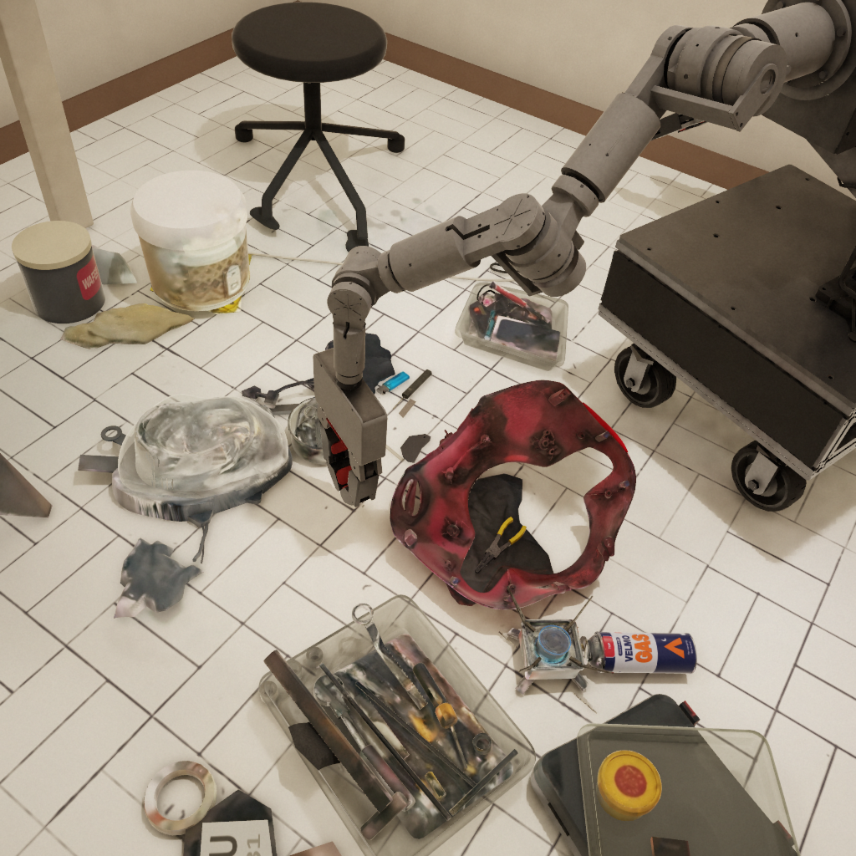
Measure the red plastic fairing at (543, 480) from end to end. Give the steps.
Physical span ≈ 40.0 cm
Opposite edges: (443, 581), (604, 420)
Span in pixels = √((604 - 443)² + (581 - 420)²) = 228 px
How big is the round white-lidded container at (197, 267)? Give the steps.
Physical span ≈ 30.6 cm
Opposite edges: (187, 170), (193, 310)
Span in pixels = √((193 - 187)² + (310 - 170)²) = 140 px
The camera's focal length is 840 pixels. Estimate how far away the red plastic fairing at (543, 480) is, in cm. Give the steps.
Depth = focal length × physical span / span in pixels = 840 × 40.0 / 228 = 147.4 cm
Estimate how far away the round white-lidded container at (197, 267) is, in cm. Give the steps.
Depth = focal length × physical span / span in pixels = 840 × 30.6 / 140 = 183.6 cm
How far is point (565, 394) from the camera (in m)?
1.510
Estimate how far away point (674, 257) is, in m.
1.519
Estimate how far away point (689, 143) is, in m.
2.464
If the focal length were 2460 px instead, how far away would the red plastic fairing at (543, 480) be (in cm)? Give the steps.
Depth = focal length × physical span / span in pixels = 2460 × 40.0 / 228 = 431.6 cm
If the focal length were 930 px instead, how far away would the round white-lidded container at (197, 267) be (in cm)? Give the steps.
Depth = focal length × physical span / span in pixels = 930 × 30.6 / 140 = 203.3 cm
